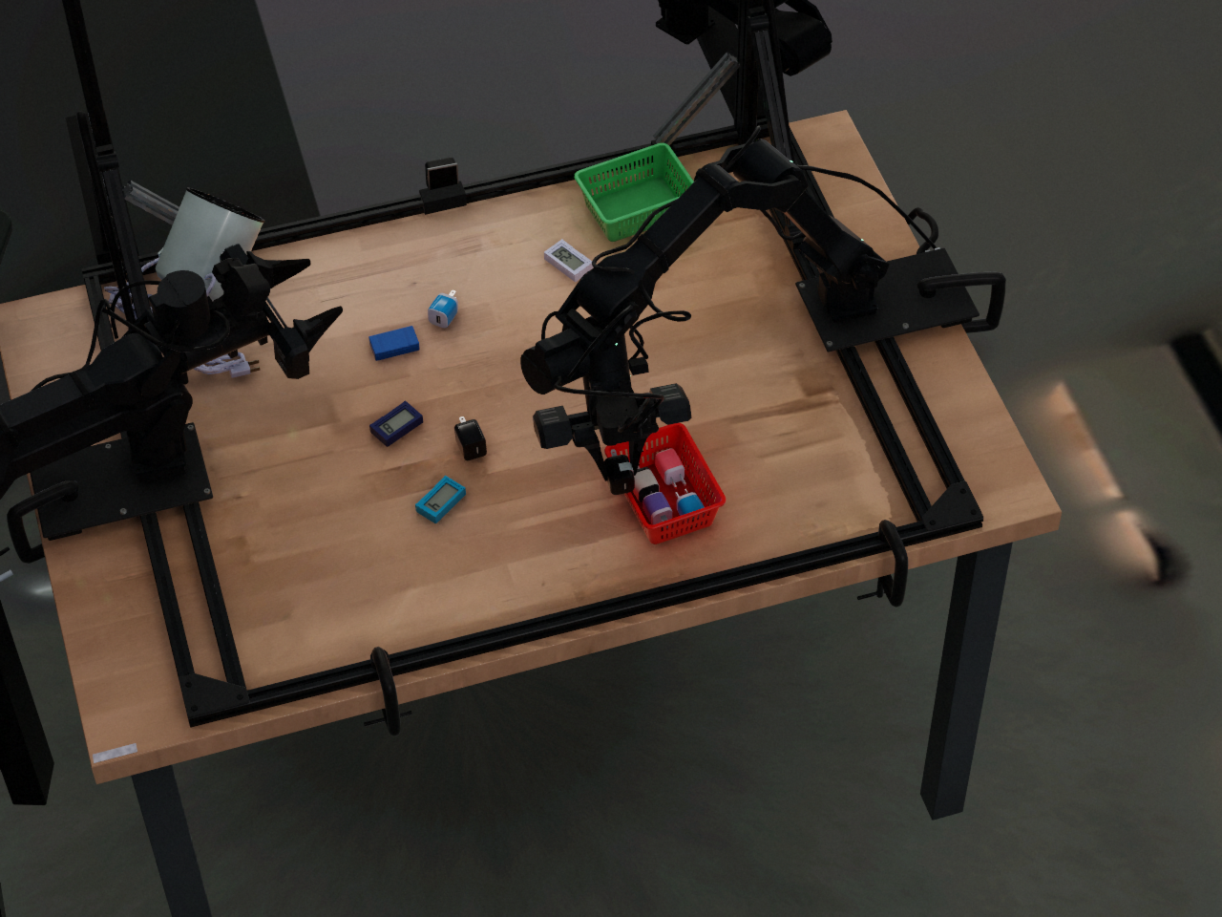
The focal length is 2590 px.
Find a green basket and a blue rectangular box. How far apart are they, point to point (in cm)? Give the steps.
Green basket: pixel (614, 218), depth ≈ 356.8 cm
Blue rectangular box: pixel (377, 344), depth ≈ 341.0 cm
Offset in the image plane ≈ 36.1 cm
Depth offset = 356.8 − 341.0 = 15.8 cm
Straight-line distance = √(offset in the image plane² + depth offset²) = √(36.1² + 15.8²) = 39.4 cm
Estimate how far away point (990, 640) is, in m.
3.500
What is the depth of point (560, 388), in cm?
298.4
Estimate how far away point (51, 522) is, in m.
3.216
